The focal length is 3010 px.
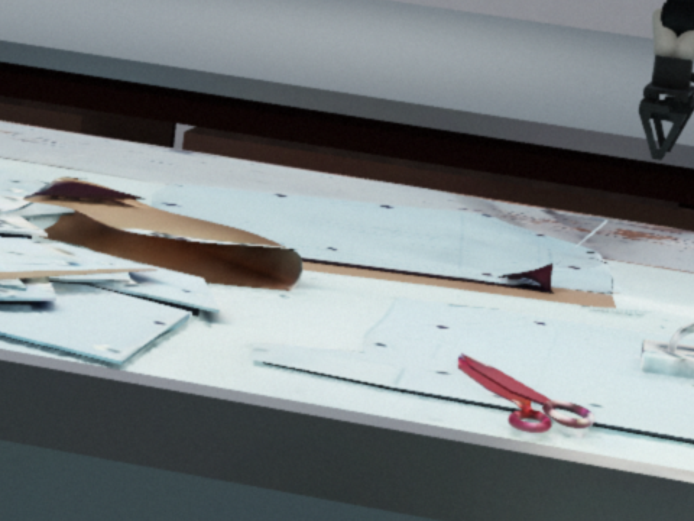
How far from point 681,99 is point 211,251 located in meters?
0.808

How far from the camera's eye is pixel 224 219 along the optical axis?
4202 mm

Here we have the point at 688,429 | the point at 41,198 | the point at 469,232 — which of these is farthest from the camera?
the point at 469,232

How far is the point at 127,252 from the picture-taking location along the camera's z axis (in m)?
3.911

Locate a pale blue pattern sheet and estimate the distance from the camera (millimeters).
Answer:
[321, 238], 4154 millimeters

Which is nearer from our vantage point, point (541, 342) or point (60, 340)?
point (60, 340)

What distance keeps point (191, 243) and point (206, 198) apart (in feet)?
1.234

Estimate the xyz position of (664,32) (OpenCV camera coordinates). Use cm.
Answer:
(46.1, -33.0, 438.4)

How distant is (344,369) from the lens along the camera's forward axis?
3408 millimetres

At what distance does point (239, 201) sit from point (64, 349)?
1033 millimetres

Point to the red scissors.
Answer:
(495, 378)

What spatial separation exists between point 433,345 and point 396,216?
2.659 feet

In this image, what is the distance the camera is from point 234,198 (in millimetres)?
4359

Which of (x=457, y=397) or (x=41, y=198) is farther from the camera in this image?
(x=41, y=198)

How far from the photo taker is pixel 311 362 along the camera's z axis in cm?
342.5

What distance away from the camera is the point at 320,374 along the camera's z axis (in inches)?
133.45

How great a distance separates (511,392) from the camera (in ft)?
11.081

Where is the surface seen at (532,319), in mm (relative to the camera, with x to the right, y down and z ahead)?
(234, 74, 3799)

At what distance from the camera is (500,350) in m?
3.602
